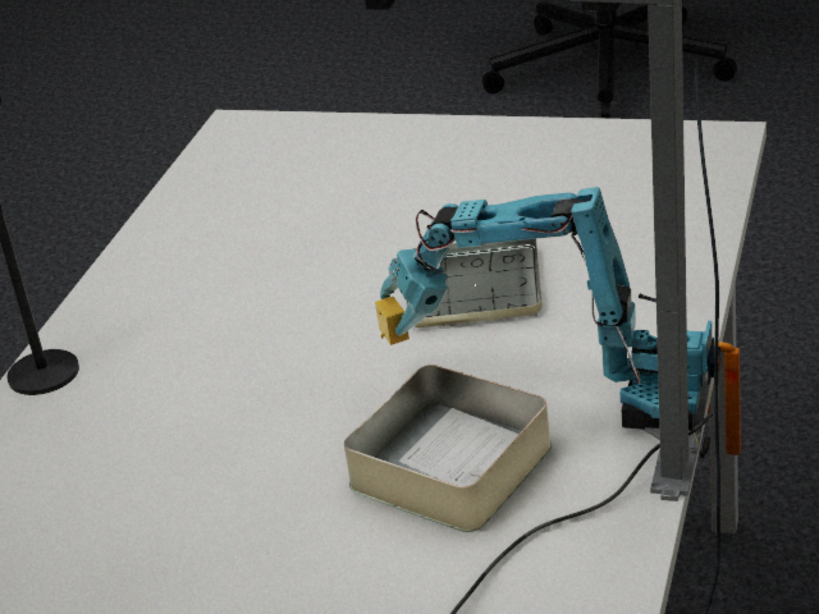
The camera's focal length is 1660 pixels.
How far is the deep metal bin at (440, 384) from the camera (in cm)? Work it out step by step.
True span ≈ 19.0 cm
Edges: (367, 419), (529, 473)
Span in the image = √((529 - 367)² + (473 - 419)²) = 171 px
Depth = focal length × true span / span in the image = 1660 × 19.0 / 171 = 184.4 cm
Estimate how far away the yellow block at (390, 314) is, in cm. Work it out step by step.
True span ≈ 5.5 cm
Edges: (387, 298), (396, 343)
Span in the image = √((396 - 387)² + (343 - 298)²) = 46 px
Depth = focal length × true span / span in the image = 1660 × 5.5 / 46 = 198.5 cm
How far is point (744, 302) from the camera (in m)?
3.360
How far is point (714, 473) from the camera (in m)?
2.725
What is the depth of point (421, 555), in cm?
172.1
